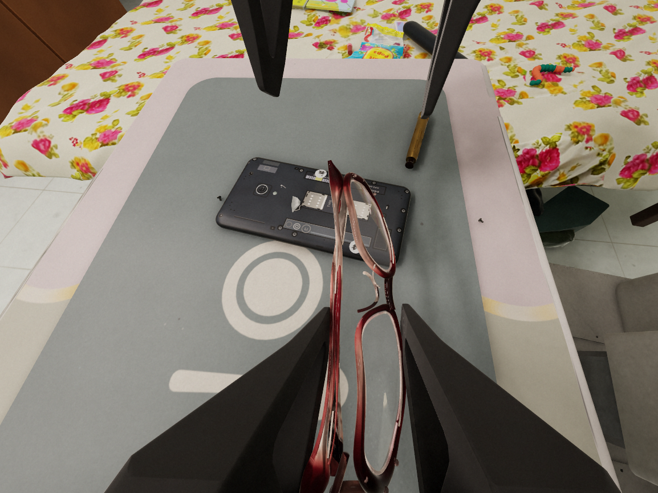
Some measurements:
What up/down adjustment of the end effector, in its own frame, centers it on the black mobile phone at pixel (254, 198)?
Up by 2.5 cm
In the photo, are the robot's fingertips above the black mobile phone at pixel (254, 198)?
No
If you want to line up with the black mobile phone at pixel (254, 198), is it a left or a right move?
Left
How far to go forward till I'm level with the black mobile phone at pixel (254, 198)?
Approximately 10.5 cm
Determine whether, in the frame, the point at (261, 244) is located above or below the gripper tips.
Above
